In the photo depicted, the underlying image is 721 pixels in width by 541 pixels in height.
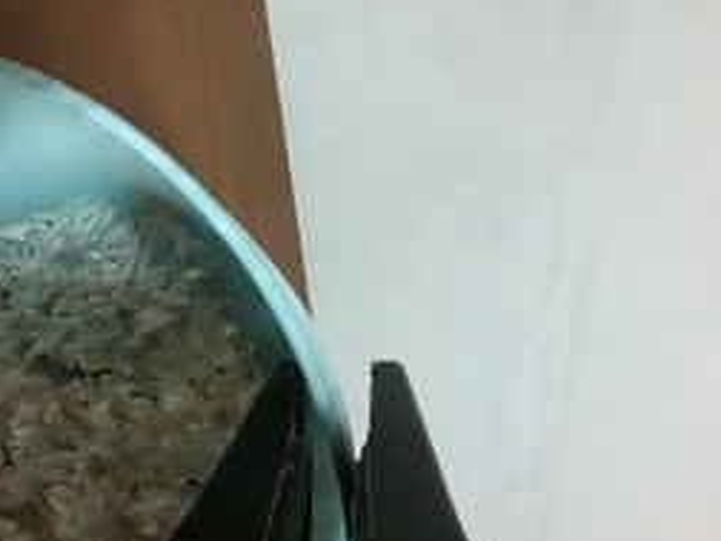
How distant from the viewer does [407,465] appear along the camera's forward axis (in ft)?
0.239

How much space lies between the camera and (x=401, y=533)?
0.064 m

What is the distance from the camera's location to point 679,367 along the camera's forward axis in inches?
15.95

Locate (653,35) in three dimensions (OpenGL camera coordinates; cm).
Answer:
(11.3, 8.9, -32.1)

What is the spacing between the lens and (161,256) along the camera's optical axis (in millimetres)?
132

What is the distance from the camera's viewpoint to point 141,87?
0.311 meters

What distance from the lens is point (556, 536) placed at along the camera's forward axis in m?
0.521

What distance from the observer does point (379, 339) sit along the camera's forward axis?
48.0cm

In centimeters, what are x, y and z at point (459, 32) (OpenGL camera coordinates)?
(4.2, 9.9, -35.3)

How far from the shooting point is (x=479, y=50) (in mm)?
353

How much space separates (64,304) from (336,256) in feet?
1.070

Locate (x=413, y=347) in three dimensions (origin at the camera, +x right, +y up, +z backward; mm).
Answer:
(31, -46, -473)

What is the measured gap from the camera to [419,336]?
18.33 inches
